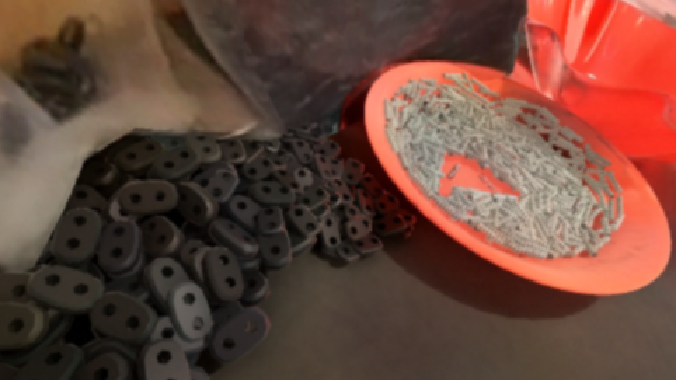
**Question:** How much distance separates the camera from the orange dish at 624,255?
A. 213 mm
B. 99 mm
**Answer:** A

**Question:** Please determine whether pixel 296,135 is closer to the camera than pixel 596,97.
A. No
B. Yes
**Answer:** B

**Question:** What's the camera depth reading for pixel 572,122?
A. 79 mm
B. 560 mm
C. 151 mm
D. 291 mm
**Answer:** D

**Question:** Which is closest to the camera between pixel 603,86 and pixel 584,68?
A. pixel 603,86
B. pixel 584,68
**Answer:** A

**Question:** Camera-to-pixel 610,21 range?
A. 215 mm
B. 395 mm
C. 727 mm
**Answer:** B

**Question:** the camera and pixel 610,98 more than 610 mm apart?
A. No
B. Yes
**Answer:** A

